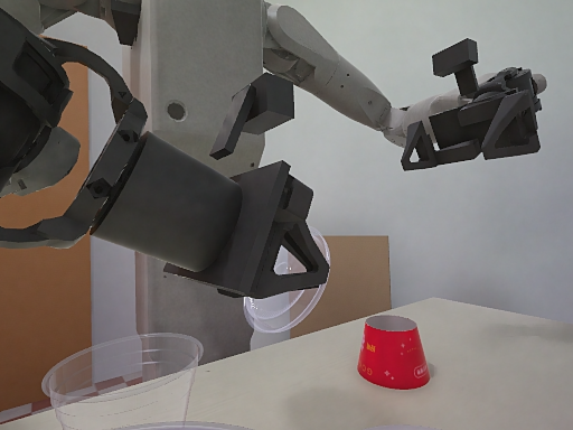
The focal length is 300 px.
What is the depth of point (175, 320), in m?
0.485
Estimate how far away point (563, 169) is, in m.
1.104
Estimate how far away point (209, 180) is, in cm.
15.1
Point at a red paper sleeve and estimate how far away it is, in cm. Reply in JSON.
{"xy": [387, 346], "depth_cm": 32.8}
